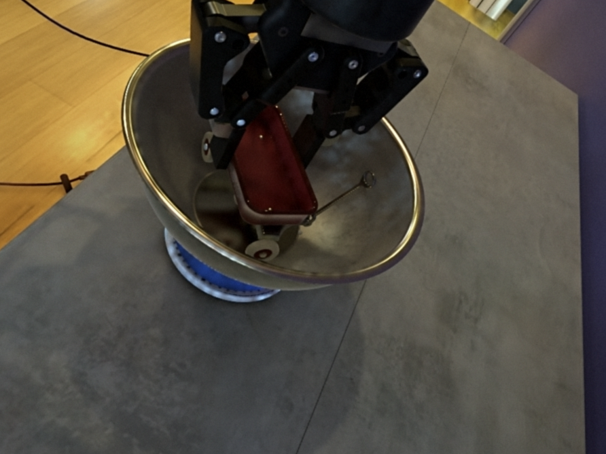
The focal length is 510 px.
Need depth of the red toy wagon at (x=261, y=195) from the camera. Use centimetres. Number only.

32.9

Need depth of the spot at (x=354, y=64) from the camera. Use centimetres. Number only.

27.1

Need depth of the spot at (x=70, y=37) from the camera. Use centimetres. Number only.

153.8

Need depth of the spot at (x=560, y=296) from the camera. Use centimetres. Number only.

52.5

